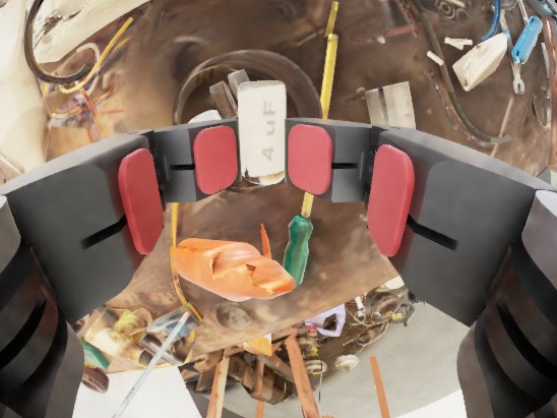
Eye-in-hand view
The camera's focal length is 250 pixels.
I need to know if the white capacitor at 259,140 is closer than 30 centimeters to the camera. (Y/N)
Y
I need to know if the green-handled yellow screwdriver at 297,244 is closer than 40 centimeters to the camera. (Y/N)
Y
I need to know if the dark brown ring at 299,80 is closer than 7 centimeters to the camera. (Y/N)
N
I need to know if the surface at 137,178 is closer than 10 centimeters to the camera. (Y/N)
Y
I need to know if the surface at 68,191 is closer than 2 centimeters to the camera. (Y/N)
N
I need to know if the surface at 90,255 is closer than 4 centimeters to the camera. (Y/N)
N
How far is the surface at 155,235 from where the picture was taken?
Approximately 8.2 centimeters
